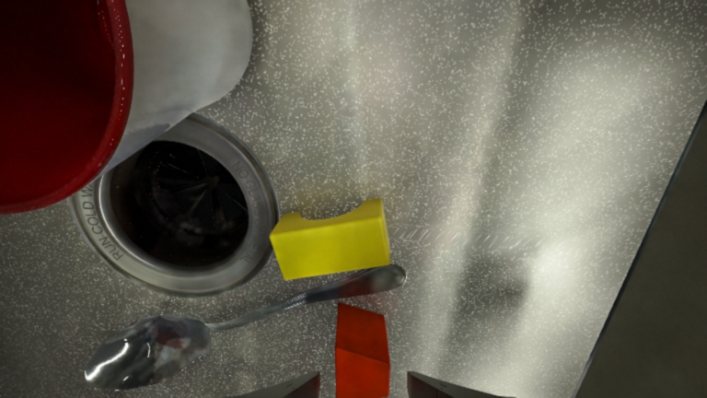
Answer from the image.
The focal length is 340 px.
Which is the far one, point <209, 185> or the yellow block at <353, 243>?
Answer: point <209, 185>
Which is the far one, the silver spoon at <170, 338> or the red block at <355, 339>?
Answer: the silver spoon
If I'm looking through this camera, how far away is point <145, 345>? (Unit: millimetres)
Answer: 237 millimetres
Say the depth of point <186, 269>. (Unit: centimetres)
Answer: 22.5 centimetres
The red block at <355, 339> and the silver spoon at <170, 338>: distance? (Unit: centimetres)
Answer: 13.5 centimetres
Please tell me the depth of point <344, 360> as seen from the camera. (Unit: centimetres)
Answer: 19.2 centimetres
